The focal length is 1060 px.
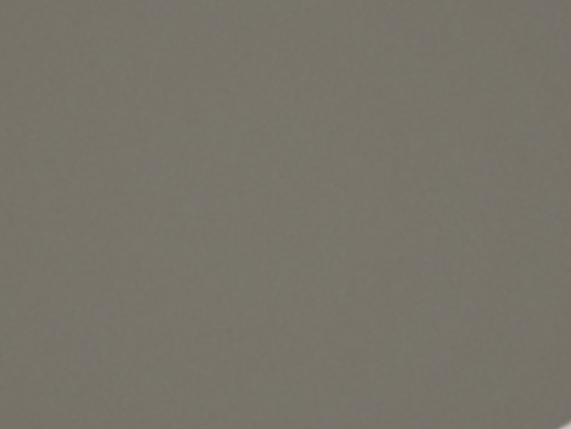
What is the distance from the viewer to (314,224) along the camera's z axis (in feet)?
7.406

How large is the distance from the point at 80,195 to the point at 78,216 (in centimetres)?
3.8

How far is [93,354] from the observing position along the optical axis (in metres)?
1.952

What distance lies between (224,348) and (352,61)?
25.47 inches

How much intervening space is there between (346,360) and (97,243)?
0.823 metres

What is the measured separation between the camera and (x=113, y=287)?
193.6 cm

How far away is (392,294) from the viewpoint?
252.2 cm

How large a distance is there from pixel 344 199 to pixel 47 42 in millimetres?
835

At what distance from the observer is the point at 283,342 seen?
230.8cm

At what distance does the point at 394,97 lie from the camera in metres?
2.302

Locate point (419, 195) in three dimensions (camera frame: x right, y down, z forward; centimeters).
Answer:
(31.1, -4.4, 247.3)

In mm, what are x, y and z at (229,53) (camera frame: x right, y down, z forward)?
(-104, -297, 1946)

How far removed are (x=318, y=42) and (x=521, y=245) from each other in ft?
3.378

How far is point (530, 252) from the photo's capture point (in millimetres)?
2885

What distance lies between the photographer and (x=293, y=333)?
232.3 cm

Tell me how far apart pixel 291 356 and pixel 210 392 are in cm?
22.9

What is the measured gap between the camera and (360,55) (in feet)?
7.180

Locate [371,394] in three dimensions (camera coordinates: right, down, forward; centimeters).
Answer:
(20.8, 43.8, 259.3)
